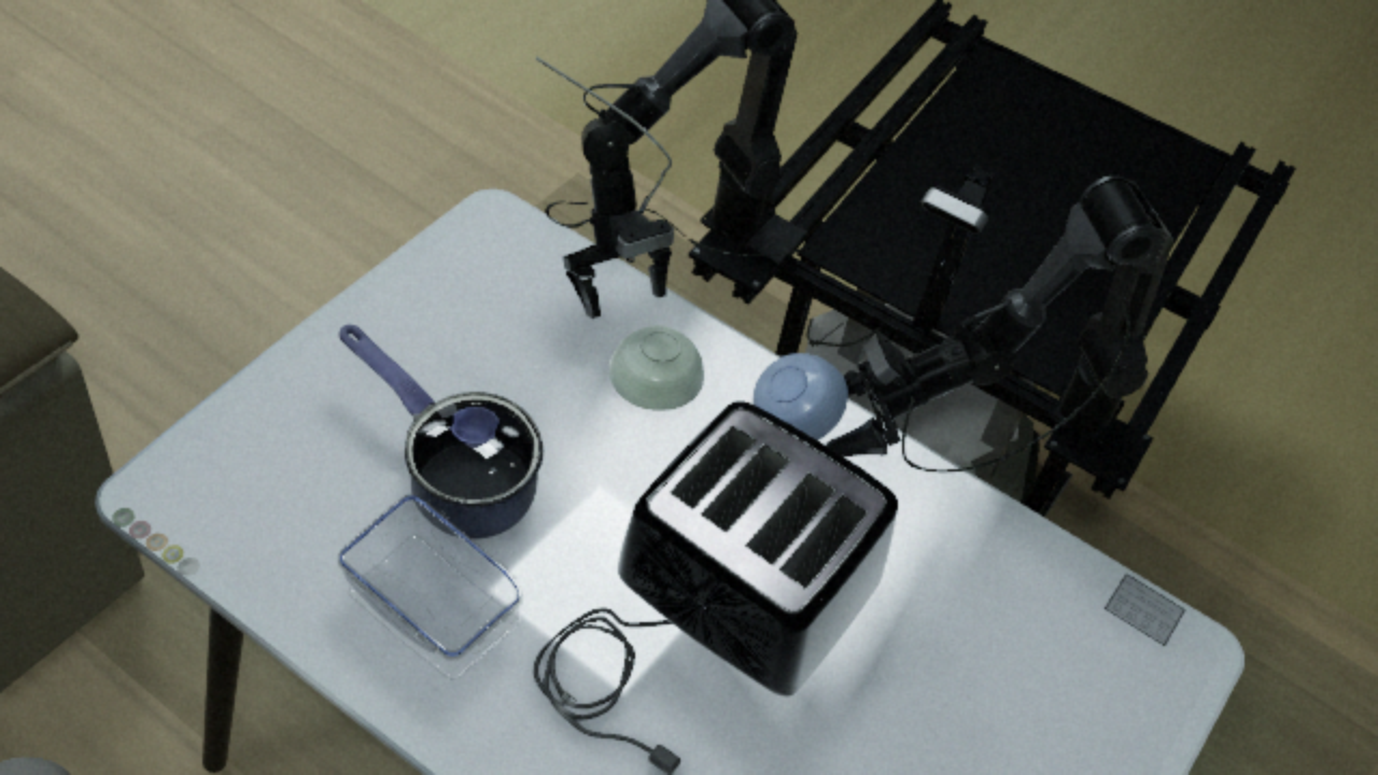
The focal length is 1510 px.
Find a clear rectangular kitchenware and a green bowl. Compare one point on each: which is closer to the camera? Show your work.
Clear rectangular kitchenware: at (442, 599), depth ≈ 172.6 cm
Green bowl: at (659, 356), depth ≈ 201.3 cm
Comparison: 172.6 < 201.3
Answer: clear rectangular kitchenware
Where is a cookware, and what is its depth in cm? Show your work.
Location: (487, 459)
Edge pixels: (404, 448), (542, 448)
Size in pixels = 542 − 404 = 138 px
True size ≈ 16.6 cm
Depth = focal length × true size / size in pixels = 1510 × 16.6 / 138 = 181.6 cm
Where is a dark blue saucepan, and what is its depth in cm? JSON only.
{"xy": [500, 522], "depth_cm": 184.6}
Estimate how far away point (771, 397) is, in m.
1.976
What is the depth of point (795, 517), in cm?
184.9
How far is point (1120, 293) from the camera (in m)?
1.907
